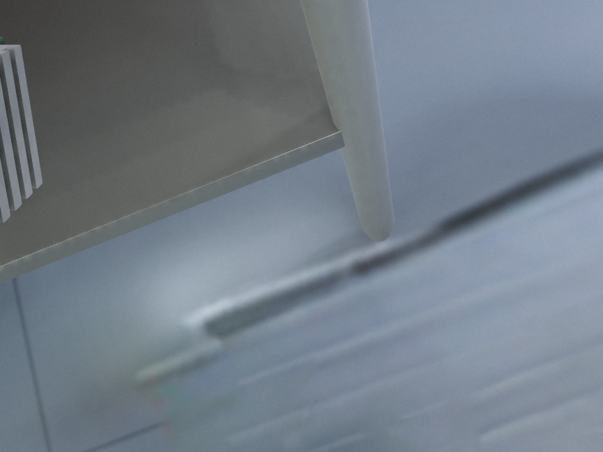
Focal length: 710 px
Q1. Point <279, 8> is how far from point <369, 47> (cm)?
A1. 17.2 centimeters

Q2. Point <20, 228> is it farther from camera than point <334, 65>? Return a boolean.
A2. true

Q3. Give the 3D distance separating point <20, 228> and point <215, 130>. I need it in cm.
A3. 17.3 centimeters

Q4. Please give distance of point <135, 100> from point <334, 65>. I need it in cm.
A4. 21.0 centimeters

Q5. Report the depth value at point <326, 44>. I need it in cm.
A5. 42.3 centimeters

